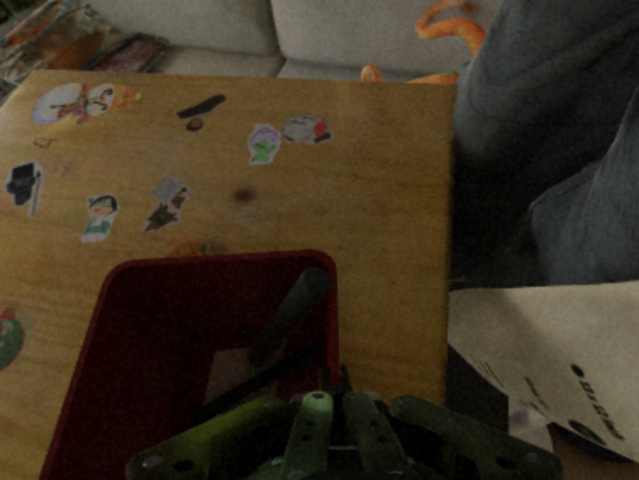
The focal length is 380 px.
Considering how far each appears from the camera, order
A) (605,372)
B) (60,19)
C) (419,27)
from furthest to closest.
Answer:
(60,19) > (419,27) > (605,372)

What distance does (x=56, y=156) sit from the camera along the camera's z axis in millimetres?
456

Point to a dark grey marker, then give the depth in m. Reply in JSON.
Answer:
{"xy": [266, 341], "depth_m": 0.238}

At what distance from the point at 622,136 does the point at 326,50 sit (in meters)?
1.161

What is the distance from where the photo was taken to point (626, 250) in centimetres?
24.2

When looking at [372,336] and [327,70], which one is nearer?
[372,336]

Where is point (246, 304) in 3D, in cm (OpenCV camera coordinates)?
(-4.8, 4.2, 25.3)

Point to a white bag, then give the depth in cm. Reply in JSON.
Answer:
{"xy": [568, 351], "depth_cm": 30.3}

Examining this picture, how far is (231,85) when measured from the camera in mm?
484

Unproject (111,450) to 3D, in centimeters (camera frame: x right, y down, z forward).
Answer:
(-10.8, 10.9, 20.2)

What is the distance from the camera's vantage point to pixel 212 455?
12.5 centimetres

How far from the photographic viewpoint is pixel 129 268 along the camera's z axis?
0.218m

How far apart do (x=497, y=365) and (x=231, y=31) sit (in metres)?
1.352

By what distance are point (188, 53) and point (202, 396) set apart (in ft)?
4.906

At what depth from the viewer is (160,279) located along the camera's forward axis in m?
0.228

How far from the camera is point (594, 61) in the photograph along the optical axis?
11.08 inches

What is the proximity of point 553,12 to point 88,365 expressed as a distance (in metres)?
0.362

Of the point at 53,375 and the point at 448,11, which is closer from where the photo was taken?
the point at 53,375

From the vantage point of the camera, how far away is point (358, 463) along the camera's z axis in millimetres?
116
